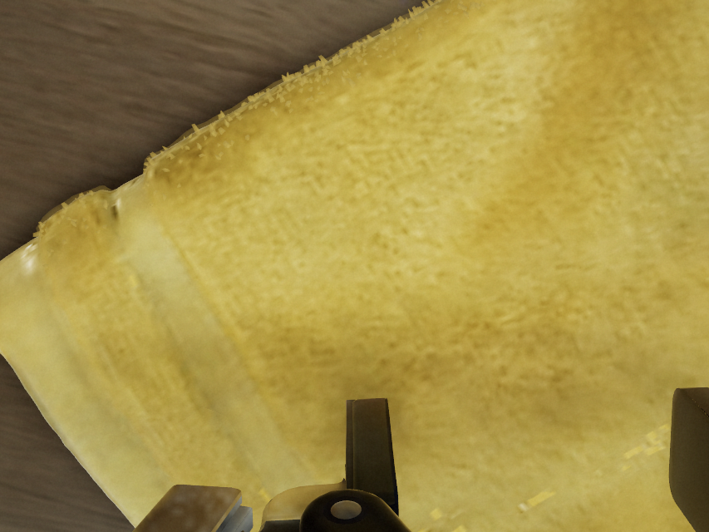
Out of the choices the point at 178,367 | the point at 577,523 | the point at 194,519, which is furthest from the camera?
the point at 577,523

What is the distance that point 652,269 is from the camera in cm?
19.7

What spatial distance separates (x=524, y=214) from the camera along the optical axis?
197 millimetres

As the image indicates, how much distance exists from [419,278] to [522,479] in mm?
51

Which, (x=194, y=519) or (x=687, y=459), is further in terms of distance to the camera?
(x=687, y=459)

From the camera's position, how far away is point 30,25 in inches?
7.96

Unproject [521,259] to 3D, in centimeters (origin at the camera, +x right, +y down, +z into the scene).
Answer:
(3.7, -0.1, 20.1)

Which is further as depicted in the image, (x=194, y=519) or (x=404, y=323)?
(x=404, y=323)

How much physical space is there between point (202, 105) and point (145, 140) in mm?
15

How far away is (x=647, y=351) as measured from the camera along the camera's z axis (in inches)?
7.63

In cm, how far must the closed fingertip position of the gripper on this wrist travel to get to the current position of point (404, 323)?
4.4

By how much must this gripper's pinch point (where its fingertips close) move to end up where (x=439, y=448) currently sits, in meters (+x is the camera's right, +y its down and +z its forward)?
(-0.013, 0.008, 0.029)

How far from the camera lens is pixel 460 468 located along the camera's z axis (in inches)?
7.88

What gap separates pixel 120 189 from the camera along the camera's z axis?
0.665 feet

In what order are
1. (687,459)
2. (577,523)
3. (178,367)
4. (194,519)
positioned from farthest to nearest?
(577,523), (178,367), (687,459), (194,519)

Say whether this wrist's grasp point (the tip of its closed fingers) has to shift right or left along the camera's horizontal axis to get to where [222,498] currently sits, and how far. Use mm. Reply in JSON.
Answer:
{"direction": "left", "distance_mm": 48}

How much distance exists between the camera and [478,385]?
0.659ft

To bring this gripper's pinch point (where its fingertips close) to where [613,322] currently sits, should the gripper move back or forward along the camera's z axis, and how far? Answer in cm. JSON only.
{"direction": "forward", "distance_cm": 2.9}

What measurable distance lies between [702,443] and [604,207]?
59 millimetres

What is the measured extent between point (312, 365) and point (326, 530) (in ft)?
0.267

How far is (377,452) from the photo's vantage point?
0.460 feet

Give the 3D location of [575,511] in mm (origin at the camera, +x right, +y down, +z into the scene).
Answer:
(52, 57, 213)

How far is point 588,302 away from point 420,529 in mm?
64

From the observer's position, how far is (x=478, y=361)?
20.2 cm

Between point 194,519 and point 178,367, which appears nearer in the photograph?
point 194,519

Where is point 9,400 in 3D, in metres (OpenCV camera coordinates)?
(-0.084, 0.033, 0.222)
